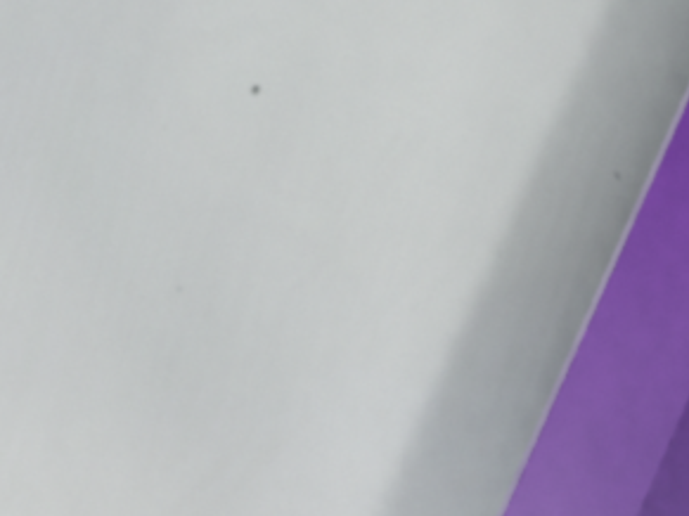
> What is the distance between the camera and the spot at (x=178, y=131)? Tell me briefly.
Around 29 centimetres.
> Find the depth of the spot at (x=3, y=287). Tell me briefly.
The depth is 29 centimetres.
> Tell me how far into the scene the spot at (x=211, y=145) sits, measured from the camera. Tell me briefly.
The camera is 29 centimetres from the spot at (x=211, y=145).
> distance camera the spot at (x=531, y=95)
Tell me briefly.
29 centimetres, roughly.
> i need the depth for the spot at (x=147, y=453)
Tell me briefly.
I'd estimate 28 centimetres.
